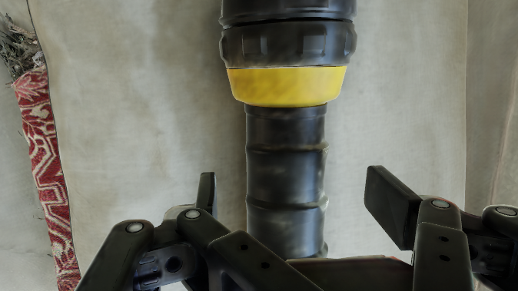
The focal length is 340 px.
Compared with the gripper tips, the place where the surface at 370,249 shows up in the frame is lower.
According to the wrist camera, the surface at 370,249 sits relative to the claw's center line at 6.4 cm down.
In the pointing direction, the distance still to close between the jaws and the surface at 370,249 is 2.7 cm.
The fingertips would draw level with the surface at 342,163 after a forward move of 3.2 cm.
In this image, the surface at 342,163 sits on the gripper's right.
